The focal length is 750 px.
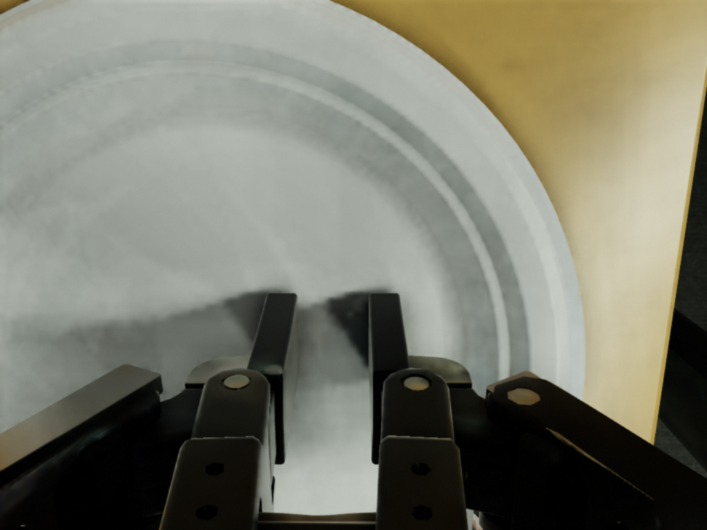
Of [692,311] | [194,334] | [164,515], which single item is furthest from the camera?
[692,311]

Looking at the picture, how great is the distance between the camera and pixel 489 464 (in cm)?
13.0

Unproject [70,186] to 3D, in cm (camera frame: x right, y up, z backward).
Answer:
(-6.5, 1.8, -17.3)

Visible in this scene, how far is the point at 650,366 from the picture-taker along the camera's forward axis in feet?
0.60

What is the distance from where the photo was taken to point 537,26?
16.6cm

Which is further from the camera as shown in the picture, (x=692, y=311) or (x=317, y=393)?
(x=692, y=311)

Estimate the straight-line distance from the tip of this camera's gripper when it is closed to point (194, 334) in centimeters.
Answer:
3.3

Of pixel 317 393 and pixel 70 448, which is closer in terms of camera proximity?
pixel 70 448

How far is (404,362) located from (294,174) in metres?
0.05

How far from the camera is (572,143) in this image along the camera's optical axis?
0.17 m

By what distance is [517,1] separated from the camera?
0.16 metres

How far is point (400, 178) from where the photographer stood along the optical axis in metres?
0.17

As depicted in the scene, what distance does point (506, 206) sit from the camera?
159 millimetres

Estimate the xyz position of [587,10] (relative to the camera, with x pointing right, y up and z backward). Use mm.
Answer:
(51, 56, -165)

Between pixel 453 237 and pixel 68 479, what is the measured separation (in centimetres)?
9.3

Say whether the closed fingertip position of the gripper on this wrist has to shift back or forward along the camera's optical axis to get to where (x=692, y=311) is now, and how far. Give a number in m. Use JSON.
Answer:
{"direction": "forward", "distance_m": 0.775}

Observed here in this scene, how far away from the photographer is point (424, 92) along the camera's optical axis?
0.505 ft

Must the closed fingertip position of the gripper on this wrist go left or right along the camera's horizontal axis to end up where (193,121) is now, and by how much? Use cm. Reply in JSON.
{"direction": "left", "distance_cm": 3.1}

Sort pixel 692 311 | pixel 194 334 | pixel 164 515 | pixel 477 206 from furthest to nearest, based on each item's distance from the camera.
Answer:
pixel 692 311
pixel 194 334
pixel 477 206
pixel 164 515

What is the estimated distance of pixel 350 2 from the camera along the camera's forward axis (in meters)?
0.17

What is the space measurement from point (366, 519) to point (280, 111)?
9.3 cm

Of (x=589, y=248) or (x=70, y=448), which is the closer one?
(x=70, y=448)

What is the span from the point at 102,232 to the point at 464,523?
11.6 cm

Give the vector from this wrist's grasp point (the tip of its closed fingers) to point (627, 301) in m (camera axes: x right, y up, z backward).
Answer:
(0.071, 0.008, 0.000)

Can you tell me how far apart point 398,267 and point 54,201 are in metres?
0.08

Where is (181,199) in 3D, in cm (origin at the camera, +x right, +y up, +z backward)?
(-4.0, 1.5, -17.4)

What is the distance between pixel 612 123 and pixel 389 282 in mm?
63
